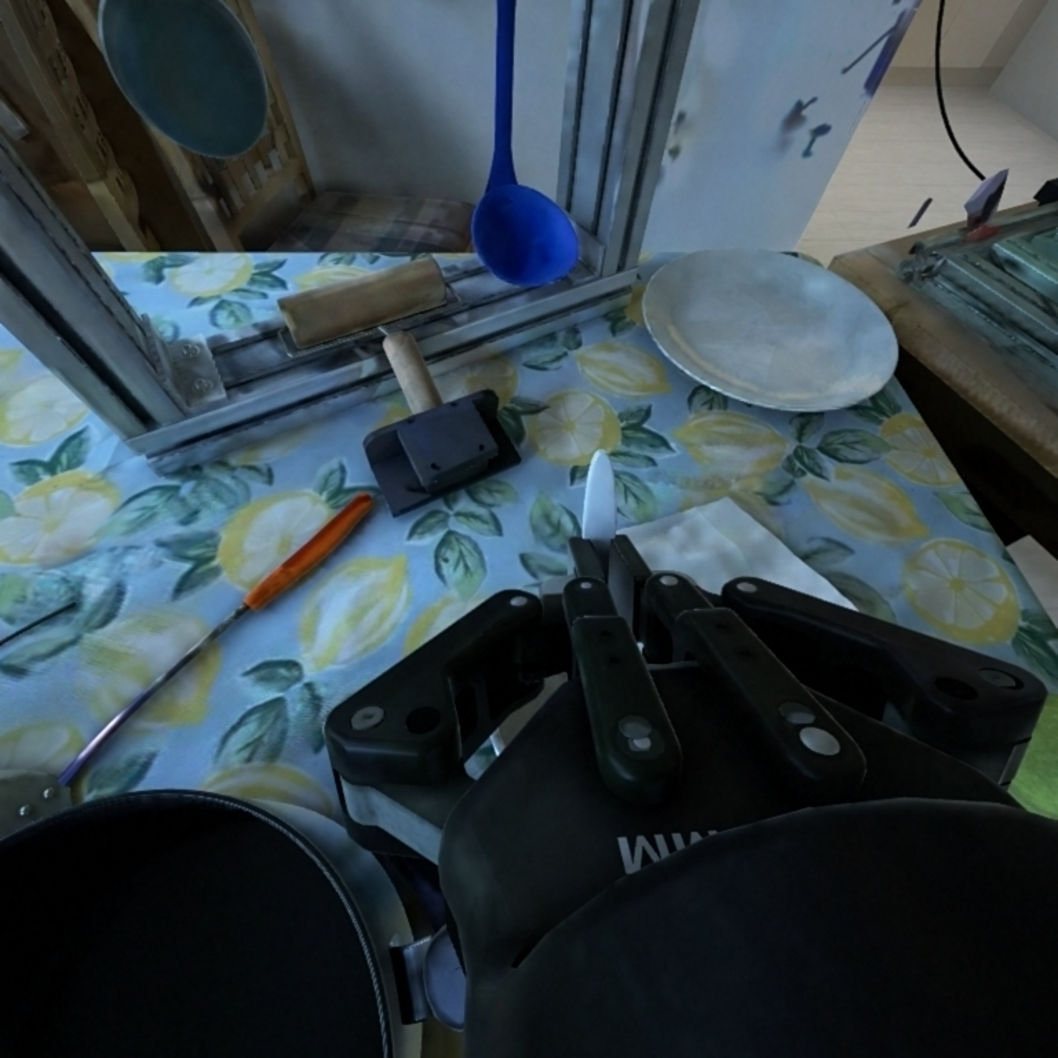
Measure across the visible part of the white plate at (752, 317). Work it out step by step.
Actual span ~ 21.9 cm
Opposite edges: (646, 288), (894, 370)
Span in the image = sqrt((894 - 646)**2 + (370 - 288)**2) = 261 px
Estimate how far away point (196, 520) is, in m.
0.33
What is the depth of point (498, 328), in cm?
40.2
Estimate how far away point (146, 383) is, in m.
0.29
